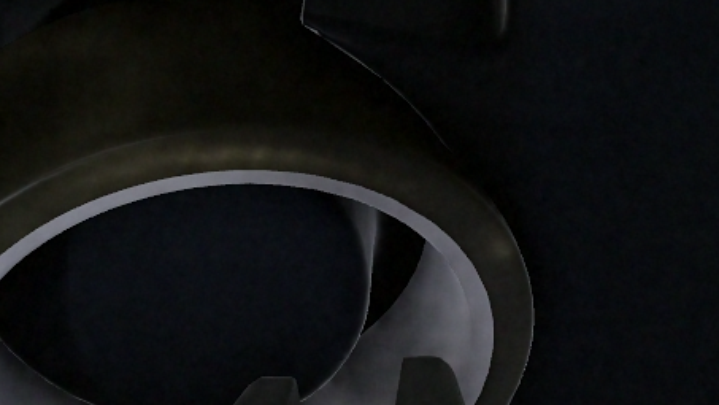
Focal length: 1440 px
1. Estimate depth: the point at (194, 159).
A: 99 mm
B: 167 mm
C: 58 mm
A
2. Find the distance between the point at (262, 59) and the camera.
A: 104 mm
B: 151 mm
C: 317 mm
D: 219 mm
A
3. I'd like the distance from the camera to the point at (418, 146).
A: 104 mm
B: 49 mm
A
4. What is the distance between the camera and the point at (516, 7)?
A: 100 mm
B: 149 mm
A
